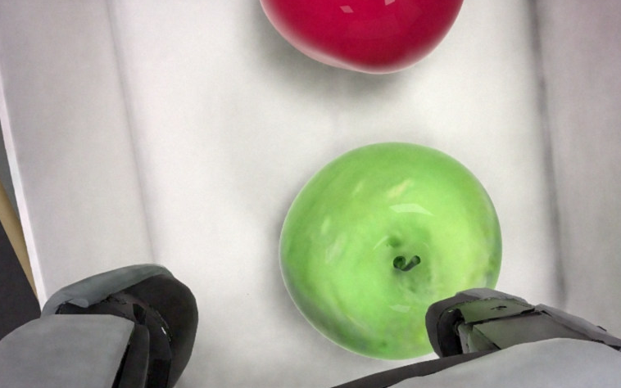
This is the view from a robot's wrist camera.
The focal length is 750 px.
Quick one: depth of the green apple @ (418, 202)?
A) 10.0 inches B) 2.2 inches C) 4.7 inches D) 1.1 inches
A
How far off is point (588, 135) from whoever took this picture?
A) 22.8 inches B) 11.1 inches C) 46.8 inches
B
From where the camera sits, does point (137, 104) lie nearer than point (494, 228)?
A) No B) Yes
A
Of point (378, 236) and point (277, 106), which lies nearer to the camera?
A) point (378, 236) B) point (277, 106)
A
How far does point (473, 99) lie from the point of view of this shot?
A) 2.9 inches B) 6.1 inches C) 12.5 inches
C
